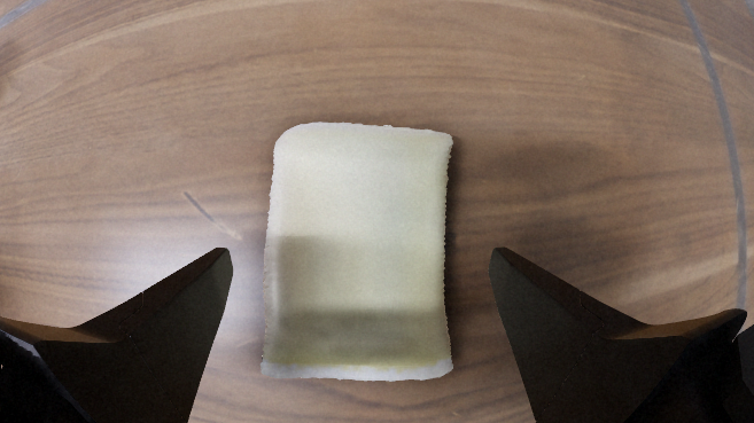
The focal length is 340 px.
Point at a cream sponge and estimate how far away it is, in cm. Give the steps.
Pixel: (336, 258)
Edges: (264, 249), (443, 253)
Span in pixels = sqrt((443 - 264)^2 + (253 - 249)^2) = 179 px
True span ≈ 7.1 cm
Depth = focal length * true span / span in pixels = 340 * 7.1 / 179 = 13.5 cm
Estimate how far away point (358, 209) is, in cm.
13.4
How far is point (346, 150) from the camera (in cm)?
13.6
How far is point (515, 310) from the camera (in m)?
0.09
